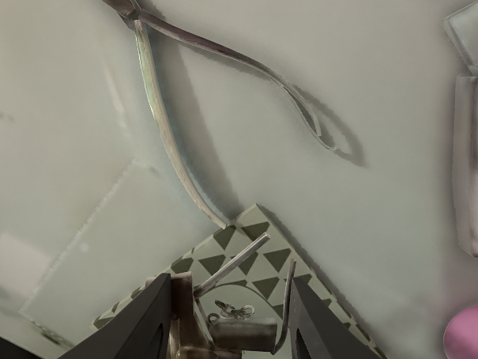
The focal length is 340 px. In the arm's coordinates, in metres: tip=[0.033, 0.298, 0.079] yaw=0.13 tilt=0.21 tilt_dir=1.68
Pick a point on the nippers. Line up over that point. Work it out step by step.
Nippers: at (133, 20)
Spot straight below the gripper: (232, 247)
Error right in the picture ≈ -0.035 m
Error up in the picture ≈ 0.085 m
Picture right, in the arm's axes = (cos(yaw), sin(yaw)) = (cos(0.13), sin(0.13)) = (0.992, 0.130)
Picture up, in the arm's axes = (-sin(yaw), cos(yaw)) = (-0.130, 0.992)
Move = error right × picture right + error up × picture up = -0.035 × (0.992, 0.130) + 0.085 × (-0.130, 0.992) = (-0.046, 0.080) m
Target = tip + move = (0.033, 0.298) + (-0.046, 0.080) = (-0.013, 0.378) m
Length of the move = √((-0.046)² + 0.080²) = 0.092 m
Lined up before moving (within 0.02 m)? 0.092 ≥ 0.02, so no
